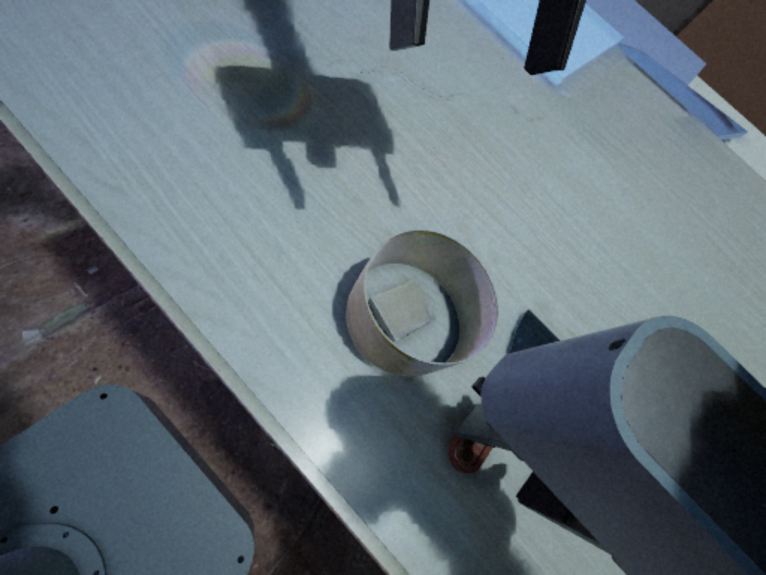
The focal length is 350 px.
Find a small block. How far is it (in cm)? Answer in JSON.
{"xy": [392, 312], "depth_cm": 31.3}
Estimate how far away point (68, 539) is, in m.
0.621
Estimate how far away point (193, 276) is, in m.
0.282
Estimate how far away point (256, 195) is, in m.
0.329
